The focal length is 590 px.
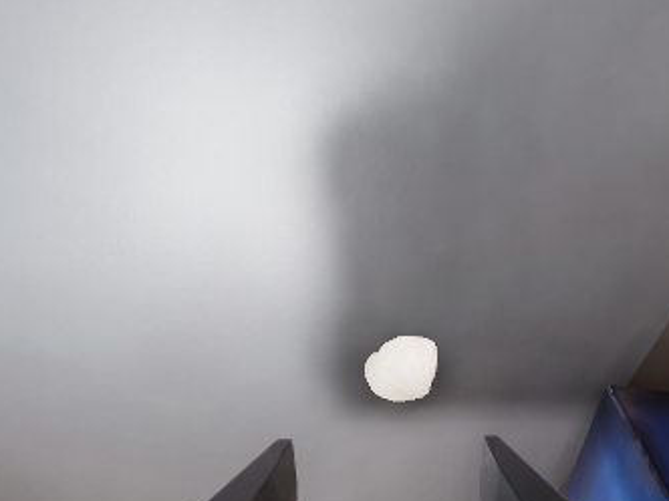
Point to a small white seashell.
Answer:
(412, 371)

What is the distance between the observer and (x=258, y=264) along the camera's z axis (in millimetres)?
138

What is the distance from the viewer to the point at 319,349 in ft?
0.475

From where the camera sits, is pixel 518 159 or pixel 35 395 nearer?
pixel 518 159

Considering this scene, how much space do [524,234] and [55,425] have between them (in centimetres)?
13.0

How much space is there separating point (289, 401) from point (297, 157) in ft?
0.208

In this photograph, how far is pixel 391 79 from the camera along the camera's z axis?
0.394ft

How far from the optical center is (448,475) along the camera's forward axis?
0.513ft

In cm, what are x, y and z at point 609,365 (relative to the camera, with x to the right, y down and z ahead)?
(7.0, 2.9, 13.9)

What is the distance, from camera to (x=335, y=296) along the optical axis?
0.139 meters

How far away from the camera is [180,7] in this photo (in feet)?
0.392

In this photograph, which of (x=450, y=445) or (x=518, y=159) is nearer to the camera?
(x=518, y=159)

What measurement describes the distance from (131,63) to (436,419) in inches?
4.23

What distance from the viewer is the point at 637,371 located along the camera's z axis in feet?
0.459

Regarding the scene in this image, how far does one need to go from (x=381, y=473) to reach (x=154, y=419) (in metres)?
0.063

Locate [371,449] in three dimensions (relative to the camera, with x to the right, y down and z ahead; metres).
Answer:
(0.011, 0.055, 0.155)

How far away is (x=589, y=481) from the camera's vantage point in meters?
0.141
